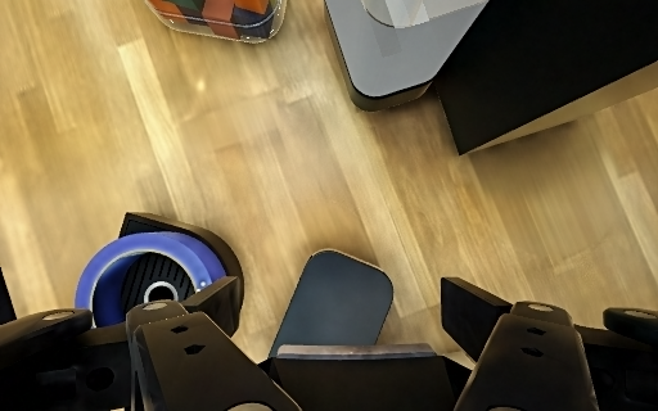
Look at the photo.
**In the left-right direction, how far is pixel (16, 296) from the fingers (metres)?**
left by 0.299 m

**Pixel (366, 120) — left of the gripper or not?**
no

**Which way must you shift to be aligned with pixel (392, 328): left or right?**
right

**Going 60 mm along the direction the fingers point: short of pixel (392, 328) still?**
yes

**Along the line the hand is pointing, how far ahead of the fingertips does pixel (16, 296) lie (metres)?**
0.124 m

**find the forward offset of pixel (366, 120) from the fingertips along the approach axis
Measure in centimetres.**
12.1 cm

